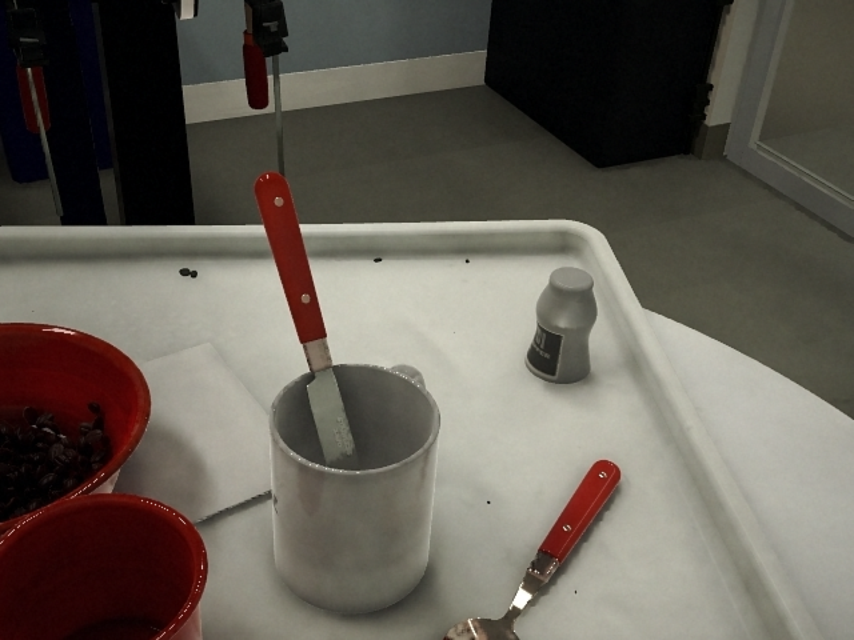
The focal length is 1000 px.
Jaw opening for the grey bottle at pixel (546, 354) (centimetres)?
3.6 cm
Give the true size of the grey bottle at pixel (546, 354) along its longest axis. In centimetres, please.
7.7 cm
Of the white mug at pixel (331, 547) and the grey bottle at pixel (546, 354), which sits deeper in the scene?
the grey bottle
